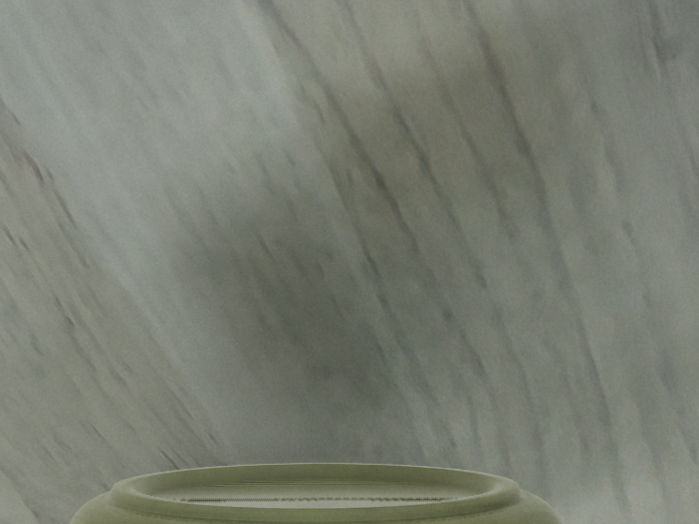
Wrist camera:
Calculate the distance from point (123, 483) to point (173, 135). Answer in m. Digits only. 0.065
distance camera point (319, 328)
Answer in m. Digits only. 0.248
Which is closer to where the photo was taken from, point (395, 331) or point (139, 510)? point (139, 510)
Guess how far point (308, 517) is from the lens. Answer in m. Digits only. 0.167
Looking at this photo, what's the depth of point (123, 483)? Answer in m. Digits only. 0.201
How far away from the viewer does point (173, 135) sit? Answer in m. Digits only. 0.219
